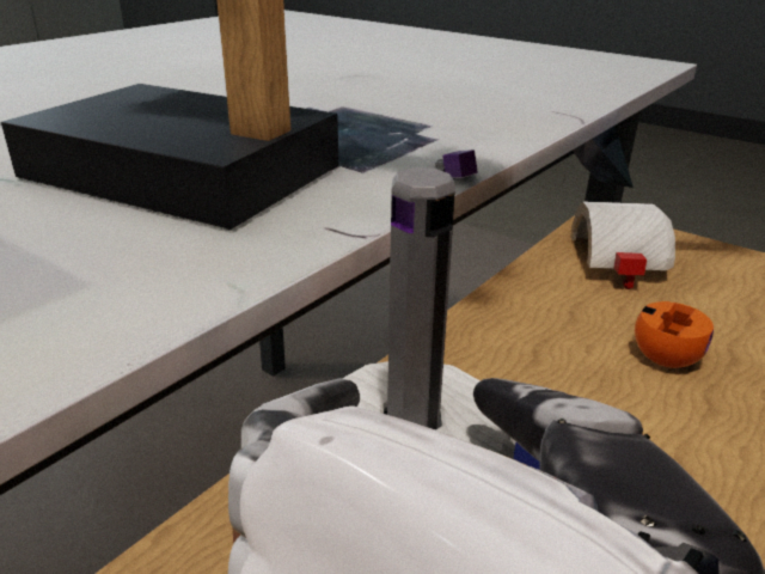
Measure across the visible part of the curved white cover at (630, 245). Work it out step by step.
Real size ≈ 6.9 cm
Opposite edges: (588, 244), (675, 247)
Size in pixels = √((675 - 588)² + (247 - 244)²) = 87 px
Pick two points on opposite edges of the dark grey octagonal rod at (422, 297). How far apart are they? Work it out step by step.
Real size ≈ 1.8 cm
Opposite edges: (389, 296), (448, 299)
Size in pixels = √((448 - 389)² + (299 - 296)²) = 59 px
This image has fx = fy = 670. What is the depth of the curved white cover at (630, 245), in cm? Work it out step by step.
Depth = focal length · real size / size in pixels = 670 · 6.9 / 87 = 53.1 cm
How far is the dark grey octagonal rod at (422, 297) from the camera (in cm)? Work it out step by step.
Depth = focal length · real size / size in pixels = 670 · 1.8 / 59 = 20.4 cm
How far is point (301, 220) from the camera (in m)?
0.421
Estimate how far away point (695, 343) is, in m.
0.419
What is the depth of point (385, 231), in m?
0.409
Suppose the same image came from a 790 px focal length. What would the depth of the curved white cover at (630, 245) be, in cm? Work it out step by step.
Depth = focal length · real size / size in pixels = 790 · 6.9 / 87 = 62.7 cm
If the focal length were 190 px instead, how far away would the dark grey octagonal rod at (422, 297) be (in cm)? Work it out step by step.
Depth = focal length · real size / size in pixels = 190 · 1.8 / 59 = 5.8 cm
